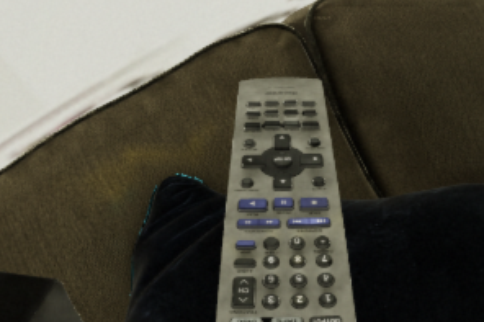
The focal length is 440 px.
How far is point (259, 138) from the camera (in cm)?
22.2
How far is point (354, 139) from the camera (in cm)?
51.1
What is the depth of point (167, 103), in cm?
43.9
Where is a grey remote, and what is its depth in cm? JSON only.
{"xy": [301, 313], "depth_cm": 14.6}
